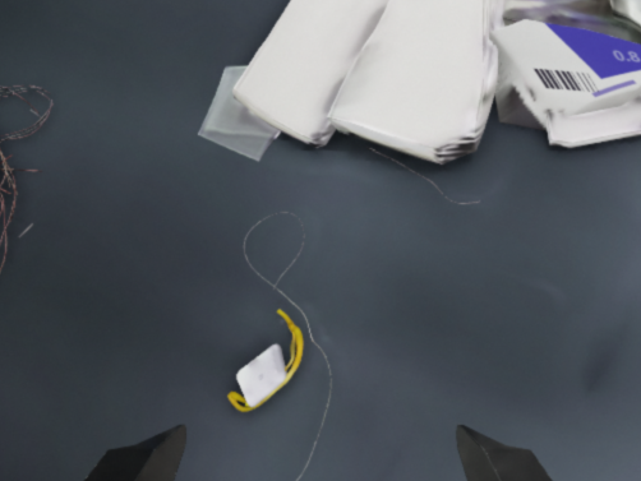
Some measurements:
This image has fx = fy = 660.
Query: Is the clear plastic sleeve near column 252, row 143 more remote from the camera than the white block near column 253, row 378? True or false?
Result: true
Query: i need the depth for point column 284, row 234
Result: around 316 mm
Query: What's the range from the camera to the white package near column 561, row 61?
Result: around 323 mm
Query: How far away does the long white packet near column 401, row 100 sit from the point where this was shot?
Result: around 318 mm
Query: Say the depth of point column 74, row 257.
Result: around 312 mm
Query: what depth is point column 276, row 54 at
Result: around 341 mm
